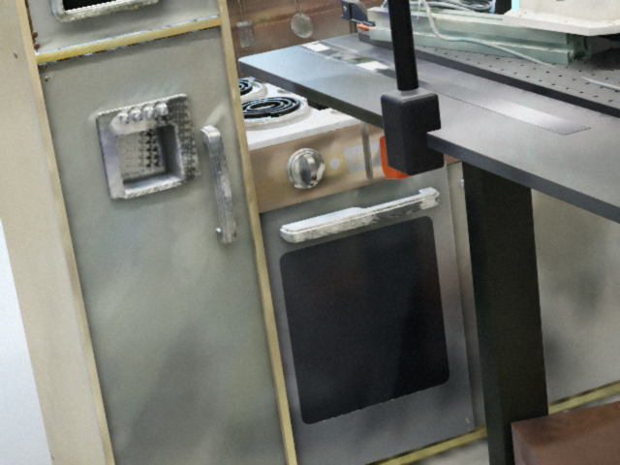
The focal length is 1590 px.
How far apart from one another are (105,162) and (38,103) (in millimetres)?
123

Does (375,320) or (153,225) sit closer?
(153,225)

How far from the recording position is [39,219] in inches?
86.69

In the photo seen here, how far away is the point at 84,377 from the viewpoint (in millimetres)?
2193

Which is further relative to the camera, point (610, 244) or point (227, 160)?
point (610, 244)

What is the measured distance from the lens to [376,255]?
2.312 m

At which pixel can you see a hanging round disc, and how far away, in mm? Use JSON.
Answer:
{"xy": [297, 26], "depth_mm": 2527}

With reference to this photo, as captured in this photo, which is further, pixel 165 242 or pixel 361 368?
pixel 361 368

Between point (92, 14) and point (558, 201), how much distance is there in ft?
2.625

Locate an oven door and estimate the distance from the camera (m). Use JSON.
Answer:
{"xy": [397, 325], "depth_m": 2.355}

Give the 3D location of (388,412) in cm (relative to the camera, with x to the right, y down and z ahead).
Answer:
(11.9, 27.0, 238.6)

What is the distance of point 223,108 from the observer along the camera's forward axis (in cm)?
216.0

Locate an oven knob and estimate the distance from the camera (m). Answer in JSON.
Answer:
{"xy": [307, 172], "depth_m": 2.209}

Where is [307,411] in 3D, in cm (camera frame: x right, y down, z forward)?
(-0.4, 26.2, 233.1)

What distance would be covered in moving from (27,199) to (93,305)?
20.0 cm

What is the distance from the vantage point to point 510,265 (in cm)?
214.7

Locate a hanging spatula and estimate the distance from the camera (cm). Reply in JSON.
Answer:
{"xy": [249, 33], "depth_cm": 249.4}

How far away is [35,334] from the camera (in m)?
2.444

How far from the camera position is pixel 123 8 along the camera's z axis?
2.053 m

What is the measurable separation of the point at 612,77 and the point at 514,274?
529mm

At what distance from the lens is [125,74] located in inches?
82.24
